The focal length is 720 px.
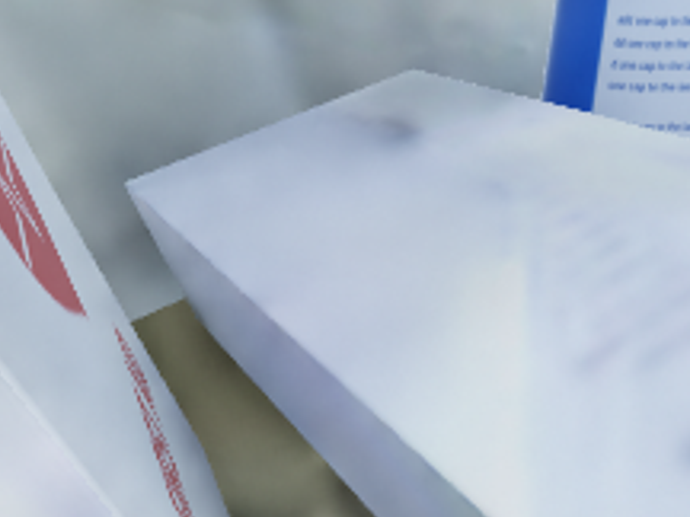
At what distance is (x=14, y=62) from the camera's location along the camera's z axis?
0.931 feet

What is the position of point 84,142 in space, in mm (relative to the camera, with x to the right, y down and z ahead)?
(-87, -37, 304)

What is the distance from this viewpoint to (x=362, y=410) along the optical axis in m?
0.125

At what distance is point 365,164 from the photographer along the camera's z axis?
8.39 inches

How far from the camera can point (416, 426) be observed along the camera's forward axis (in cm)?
11.3

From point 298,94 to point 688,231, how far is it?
221mm

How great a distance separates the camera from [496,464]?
0.329 feet

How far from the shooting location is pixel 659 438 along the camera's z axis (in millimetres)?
94

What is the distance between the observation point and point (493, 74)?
378 millimetres

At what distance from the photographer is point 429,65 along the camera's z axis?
35.8cm

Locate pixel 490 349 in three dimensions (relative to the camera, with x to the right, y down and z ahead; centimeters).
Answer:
(2.7, 1.6, 12.4)

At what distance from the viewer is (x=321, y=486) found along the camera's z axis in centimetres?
20.3

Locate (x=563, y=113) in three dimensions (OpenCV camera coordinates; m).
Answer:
(0.065, -0.040, 0.208)
